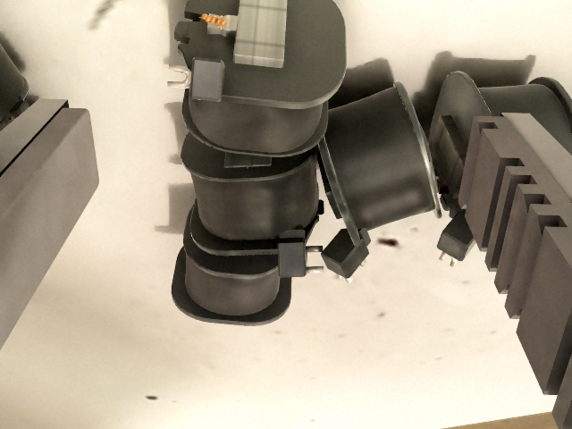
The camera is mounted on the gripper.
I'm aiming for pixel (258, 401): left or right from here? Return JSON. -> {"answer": "left"}
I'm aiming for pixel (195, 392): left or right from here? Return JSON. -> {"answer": "left"}
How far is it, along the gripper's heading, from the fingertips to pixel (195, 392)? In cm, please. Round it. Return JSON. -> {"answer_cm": 13}
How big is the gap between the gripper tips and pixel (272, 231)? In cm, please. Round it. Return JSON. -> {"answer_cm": 6}
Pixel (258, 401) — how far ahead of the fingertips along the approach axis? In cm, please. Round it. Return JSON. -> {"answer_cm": 13}
